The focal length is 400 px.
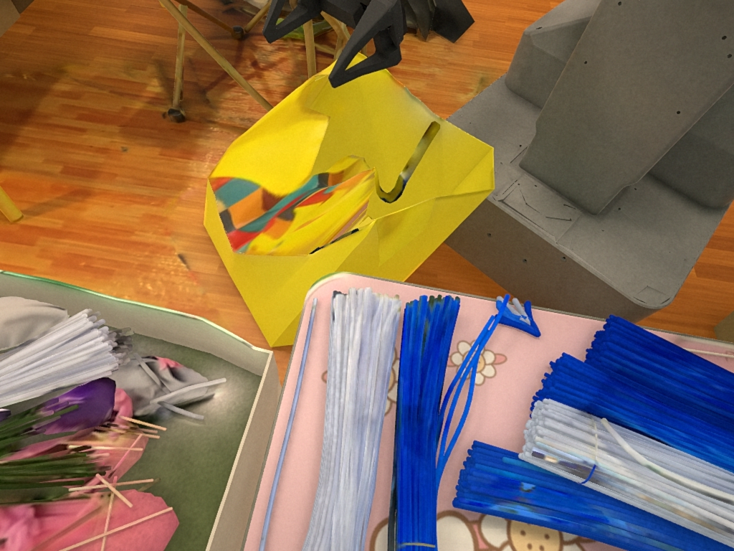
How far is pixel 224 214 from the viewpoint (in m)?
0.760

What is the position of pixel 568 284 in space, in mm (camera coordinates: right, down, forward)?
(349, 16, 692)

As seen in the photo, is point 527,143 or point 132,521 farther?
point 527,143

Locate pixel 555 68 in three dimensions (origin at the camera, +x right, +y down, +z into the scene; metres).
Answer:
(0.354, -0.388, 0.747)

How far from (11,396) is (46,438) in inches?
3.03

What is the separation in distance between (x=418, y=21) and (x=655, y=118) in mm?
1006

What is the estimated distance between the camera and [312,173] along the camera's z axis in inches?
37.72

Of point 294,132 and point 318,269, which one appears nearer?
point 318,269

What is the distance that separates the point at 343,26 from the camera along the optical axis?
0.955 metres

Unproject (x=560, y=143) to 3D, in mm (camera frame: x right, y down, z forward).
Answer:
(318, -216, 655)

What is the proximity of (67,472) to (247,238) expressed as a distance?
1.401ft

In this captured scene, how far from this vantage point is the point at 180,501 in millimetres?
535

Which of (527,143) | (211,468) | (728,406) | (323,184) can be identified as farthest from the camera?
(527,143)

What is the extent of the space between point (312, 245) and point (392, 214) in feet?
0.603

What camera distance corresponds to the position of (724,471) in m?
0.367

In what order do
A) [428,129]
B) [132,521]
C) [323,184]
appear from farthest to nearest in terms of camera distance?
[323,184], [428,129], [132,521]

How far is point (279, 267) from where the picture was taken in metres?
0.690

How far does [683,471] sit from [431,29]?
1388 mm

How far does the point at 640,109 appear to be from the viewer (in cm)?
54.3

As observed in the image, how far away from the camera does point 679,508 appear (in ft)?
1.114

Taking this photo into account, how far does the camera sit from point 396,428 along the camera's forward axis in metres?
0.403

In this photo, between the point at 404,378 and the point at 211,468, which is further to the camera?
the point at 211,468

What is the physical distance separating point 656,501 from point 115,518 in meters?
0.591
